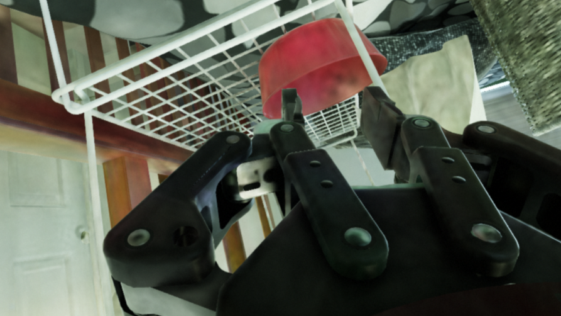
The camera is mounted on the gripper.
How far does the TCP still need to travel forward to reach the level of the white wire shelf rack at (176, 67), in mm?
111

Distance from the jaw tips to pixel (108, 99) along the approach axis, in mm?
110

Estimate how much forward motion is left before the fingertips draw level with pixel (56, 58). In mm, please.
136

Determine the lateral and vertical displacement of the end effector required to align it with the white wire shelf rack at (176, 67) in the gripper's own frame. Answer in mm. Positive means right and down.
[-93, 19]

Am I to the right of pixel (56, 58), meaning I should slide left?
yes

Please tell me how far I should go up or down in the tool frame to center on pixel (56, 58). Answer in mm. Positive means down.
20

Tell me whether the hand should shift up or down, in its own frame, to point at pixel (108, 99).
down

